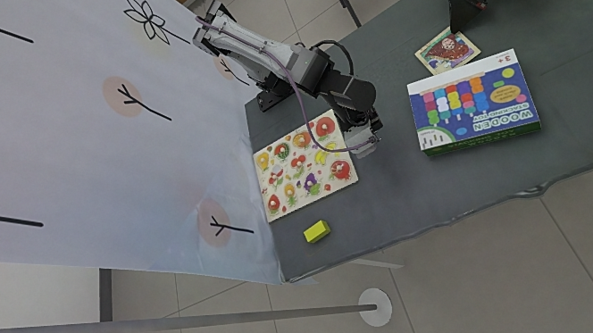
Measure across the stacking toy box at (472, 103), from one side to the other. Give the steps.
Actual span: about 17.5 cm
Edges: (463, 65), (482, 143)
Apparent span = sqrt((482 - 463)^2 + (143 - 65)^2) = 80 px
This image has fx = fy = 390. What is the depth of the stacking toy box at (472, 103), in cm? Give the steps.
Depth = focal length * actual span / apparent span = 390 * 17.5 / 80 = 85.3 cm
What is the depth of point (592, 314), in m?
1.202
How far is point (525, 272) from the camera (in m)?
1.329
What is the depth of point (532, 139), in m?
0.789
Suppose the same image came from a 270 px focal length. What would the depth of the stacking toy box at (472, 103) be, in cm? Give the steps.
Depth = focal length * actual span / apparent span = 270 * 17.5 / 80 = 59.1 cm
